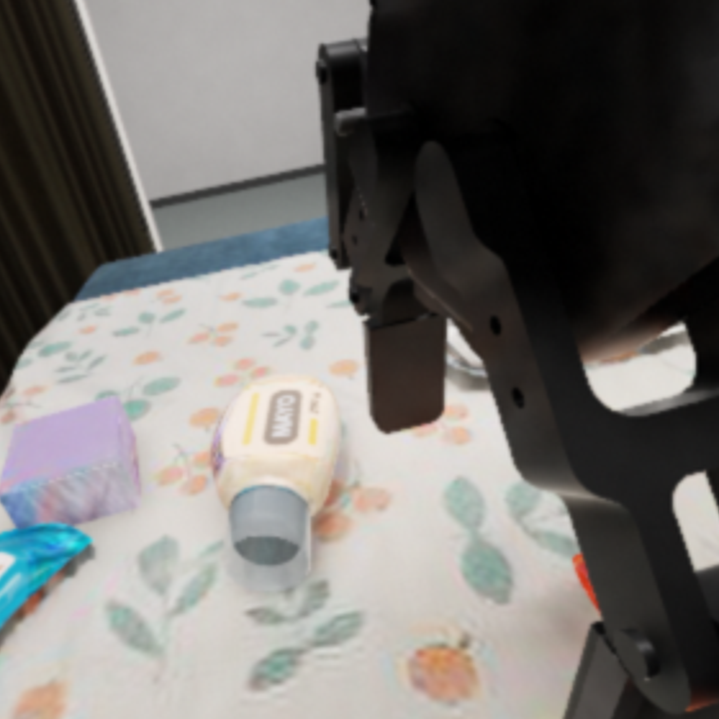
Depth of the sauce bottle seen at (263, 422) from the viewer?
30.9 cm
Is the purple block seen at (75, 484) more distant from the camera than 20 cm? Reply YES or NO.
YES
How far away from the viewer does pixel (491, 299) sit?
6.6 cm
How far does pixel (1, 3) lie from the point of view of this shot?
71.9 cm
